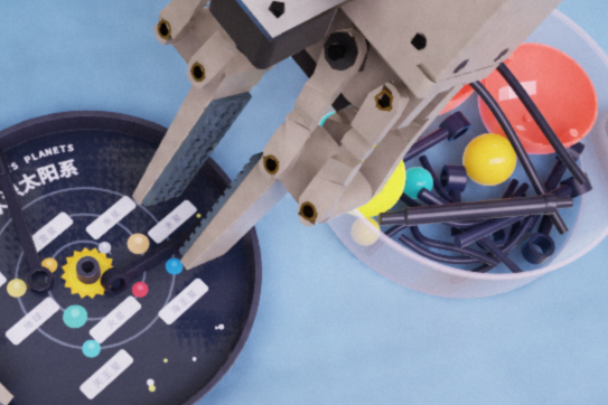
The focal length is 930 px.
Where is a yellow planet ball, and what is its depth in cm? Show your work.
Location: (487, 152)
Edge pixels: (462, 159), (516, 159)
Span in pixels = 516 − 462 = 54 px
Physical span ≈ 2.0 cm
Depth = focal length × physical span / span in pixels = 930 × 2.0 / 54 = 34.4 cm
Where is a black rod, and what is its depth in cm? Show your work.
Location: (478, 209)
Edge pixels: (378, 217), (573, 201)
Span in pixels = √((573 − 378)² + (217 − 201)²) = 196 px
Physical span ≈ 7.7 cm
Depth = focal length × physical span / span in pixels = 930 × 7.7 / 196 = 36.5 cm
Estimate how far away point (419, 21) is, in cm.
22.8
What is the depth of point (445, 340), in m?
0.355
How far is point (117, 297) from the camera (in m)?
0.343
